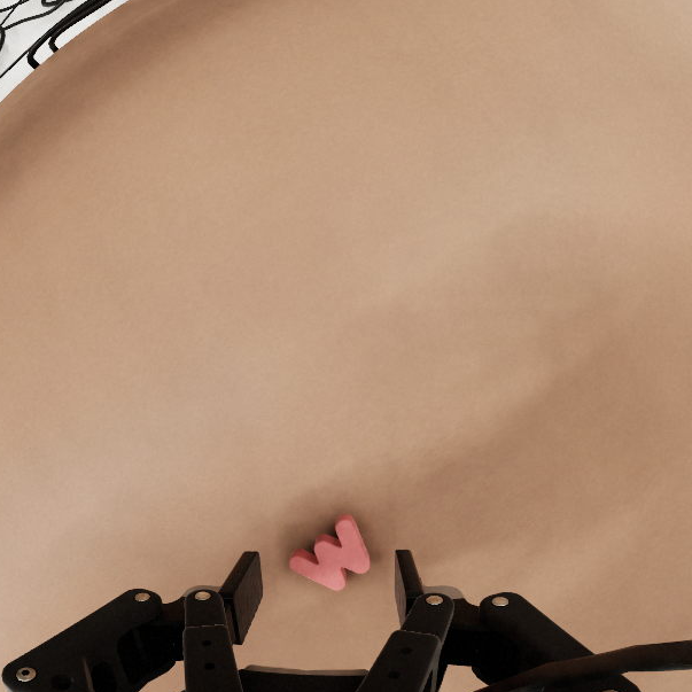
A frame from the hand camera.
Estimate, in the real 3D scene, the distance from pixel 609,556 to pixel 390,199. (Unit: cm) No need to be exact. About 21 cm
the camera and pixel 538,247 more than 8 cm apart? Yes
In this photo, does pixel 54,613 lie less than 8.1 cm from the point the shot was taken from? No
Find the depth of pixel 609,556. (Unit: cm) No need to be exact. About 15 cm
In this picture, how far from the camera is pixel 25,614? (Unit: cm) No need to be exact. About 15 cm
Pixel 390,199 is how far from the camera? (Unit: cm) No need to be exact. About 17 cm
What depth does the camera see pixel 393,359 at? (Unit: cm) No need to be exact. About 16 cm
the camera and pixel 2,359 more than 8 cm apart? Yes
